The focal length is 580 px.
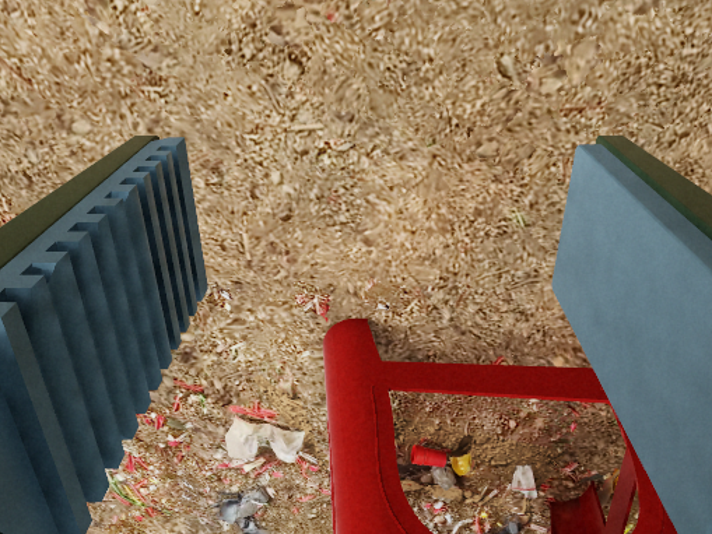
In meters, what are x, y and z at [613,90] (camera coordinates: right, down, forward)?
(0.174, -0.120, 0.389)

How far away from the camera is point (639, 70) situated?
15.05 inches

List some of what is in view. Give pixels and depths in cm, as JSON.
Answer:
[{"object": "small red plastic cap", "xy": [435, 459], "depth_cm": 54.3}, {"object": "pale scrap", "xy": [525, 474], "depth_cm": 56.4}, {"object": "off-white crumpled scrap", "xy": [256, 436], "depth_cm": 55.1}, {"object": "grey scrap", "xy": [232, 505], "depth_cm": 60.1}]

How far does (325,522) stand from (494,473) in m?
0.19

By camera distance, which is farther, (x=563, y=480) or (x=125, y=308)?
(x=563, y=480)

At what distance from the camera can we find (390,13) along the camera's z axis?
0.37 meters

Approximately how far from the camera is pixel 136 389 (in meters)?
0.06

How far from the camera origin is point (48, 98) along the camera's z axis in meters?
0.41

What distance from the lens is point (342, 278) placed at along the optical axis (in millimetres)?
468

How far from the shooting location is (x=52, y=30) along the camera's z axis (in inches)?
15.11

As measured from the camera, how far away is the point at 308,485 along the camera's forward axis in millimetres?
585

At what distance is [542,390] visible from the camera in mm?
410

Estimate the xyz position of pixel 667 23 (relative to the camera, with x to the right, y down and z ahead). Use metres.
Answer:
(0.199, -0.156, 0.368)

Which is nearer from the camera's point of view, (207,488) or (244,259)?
(244,259)

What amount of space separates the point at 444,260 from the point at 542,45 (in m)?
0.17

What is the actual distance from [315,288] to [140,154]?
0.40 m

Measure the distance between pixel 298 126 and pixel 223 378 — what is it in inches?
9.62

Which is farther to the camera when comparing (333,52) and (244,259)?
(244,259)
